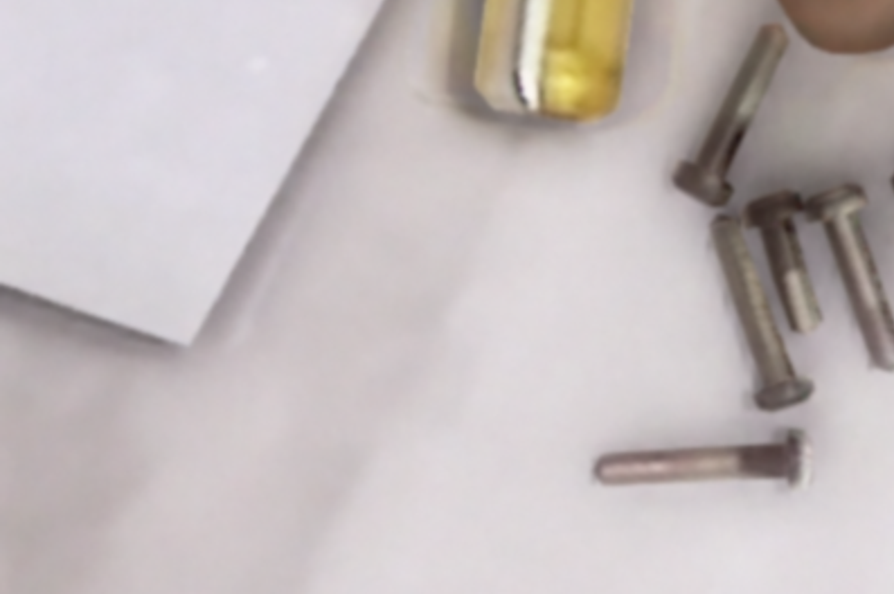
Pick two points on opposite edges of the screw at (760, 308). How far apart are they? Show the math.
Real size ≈ 2.1 cm
Edge pixels: (736, 218), (788, 407)
Size in pixels = √((788 − 736)² + (407 − 218)²) = 196 px
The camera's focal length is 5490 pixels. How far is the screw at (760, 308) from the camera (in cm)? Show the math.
Distance = focal length × real size / size in pixels = 5490 × 2.1 / 196 = 58.8 cm
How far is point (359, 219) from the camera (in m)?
0.582
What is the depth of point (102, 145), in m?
0.574
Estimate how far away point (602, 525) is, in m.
0.580
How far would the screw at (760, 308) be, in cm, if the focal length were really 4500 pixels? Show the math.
Distance = focal length × real size / size in pixels = 4500 × 2.1 / 196 = 48.2 cm
